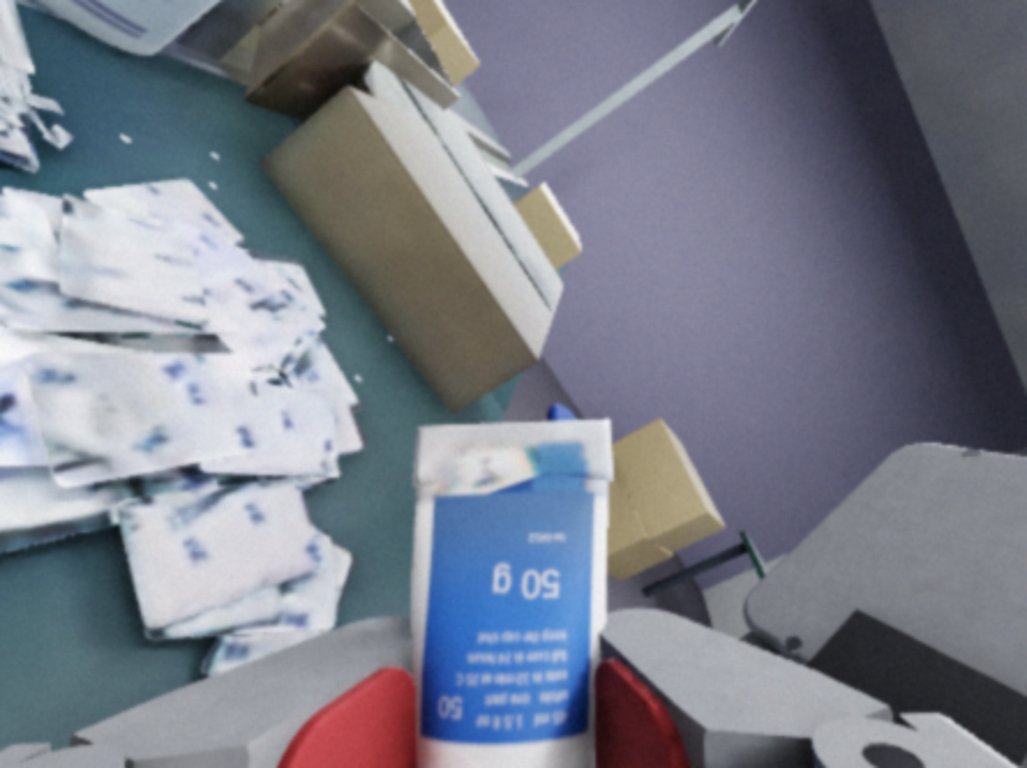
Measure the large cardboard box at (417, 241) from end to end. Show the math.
Physical size ≈ 24.8 cm
Edge pixels: (316, 111), (520, 373)
Size in the image = √((520 - 316)² + (373 - 111)²) = 332 px
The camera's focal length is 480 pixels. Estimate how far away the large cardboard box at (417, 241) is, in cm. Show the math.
Depth = focal length · physical size / size in the image = 480 · 24.8 / 332 = 35.9 cm
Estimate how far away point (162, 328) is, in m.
0.184
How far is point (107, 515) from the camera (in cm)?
15.9
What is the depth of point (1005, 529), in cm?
15.1
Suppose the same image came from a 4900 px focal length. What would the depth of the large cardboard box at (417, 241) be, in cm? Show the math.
Depth = focal length · physical size / size in the image = 4900 · 24.8 / 332 = 366.0 cm
